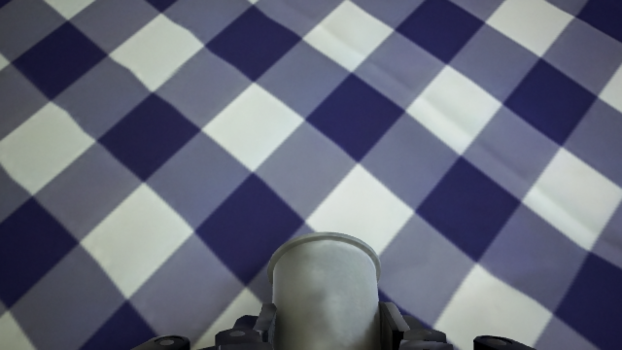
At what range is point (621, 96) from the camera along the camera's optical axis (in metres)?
0.27

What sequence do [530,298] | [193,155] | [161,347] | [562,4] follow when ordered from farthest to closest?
[562,4]
[193,155]
[530,298]
[161,347]

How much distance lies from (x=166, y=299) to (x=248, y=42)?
0.16 metres

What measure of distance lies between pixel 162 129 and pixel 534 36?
0.24 meters

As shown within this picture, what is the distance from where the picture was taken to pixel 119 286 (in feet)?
0.72

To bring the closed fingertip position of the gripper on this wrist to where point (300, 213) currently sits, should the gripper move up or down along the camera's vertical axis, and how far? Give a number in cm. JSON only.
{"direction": "up", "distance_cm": 3.8}

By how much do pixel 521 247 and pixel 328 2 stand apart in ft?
0.62

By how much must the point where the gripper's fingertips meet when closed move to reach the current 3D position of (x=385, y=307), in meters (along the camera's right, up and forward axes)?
(0.020, 0.012, -0.014)

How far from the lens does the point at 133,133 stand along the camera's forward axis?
0.25 metres

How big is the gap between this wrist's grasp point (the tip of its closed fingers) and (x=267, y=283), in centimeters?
5.9

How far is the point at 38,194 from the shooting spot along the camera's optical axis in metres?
0.24

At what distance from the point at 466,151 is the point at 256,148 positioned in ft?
0.39

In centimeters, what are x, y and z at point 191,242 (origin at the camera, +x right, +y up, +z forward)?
(-6.2, -3.5, 23.0)

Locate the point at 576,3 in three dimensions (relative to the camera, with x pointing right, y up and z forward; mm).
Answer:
(175, 113, 292)

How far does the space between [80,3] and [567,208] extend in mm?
320

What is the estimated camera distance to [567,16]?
28.8 cm

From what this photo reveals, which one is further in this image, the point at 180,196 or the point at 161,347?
the point at 180,196

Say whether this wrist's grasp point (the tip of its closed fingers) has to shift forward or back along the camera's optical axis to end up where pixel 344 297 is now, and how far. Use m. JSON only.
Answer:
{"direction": "back", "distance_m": 0.020}

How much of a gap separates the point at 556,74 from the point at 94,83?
28.0cm

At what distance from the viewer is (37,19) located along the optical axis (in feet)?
0.93

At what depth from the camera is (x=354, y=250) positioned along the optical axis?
169mm

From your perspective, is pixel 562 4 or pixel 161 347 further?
pixel 562 4

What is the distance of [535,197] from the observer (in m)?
0.24

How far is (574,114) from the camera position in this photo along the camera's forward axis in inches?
10.26

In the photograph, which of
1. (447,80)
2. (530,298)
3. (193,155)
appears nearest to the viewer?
(530,298)

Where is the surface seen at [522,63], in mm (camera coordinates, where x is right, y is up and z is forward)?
(131, 69, 274)

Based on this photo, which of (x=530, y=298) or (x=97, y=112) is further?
(x=97, y=112)
